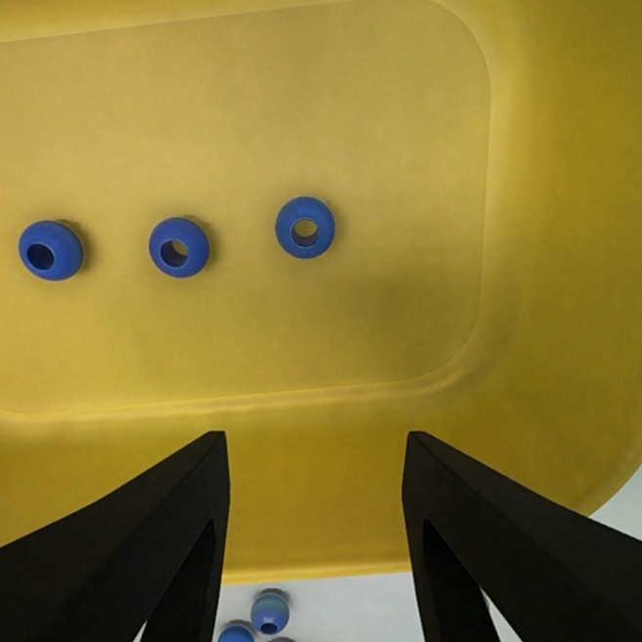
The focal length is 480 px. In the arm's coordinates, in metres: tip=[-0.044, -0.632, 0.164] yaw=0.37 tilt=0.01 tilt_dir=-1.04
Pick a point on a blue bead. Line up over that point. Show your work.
Blue bead: at (165, 249)
Going straight down, the gripper lands at: (310, 291)
Gap right in the picture ≈ -0.045 m
Gap up in the picture ≈ 0.016 m
Picture right, in the arm's axes = (cos(yaw), sin(yaw)) = (cos(0.37), sin(0.37)) = (0.932, 0.362)
Picture up, in the arm's axes = (-sin(yaw), cos(yaw)) = (-0.362, 0.932)
Move = gap right × picture right + gap up × picture up = -0.045 × (0.932, 0.362) + 0.016 × (-0.362, 0.932) = (-0.048, -0.001) m
New position = tip + move = (-0.044, -0.632) + (-0.048, -0.001) = (-0.092, -0.633) m
Length of the move = √((-0.048)² + (-0.001)²) = 0.048 m
Lined up before the move (within 0.02 m)? 0.048 ≥ 0.02, so no
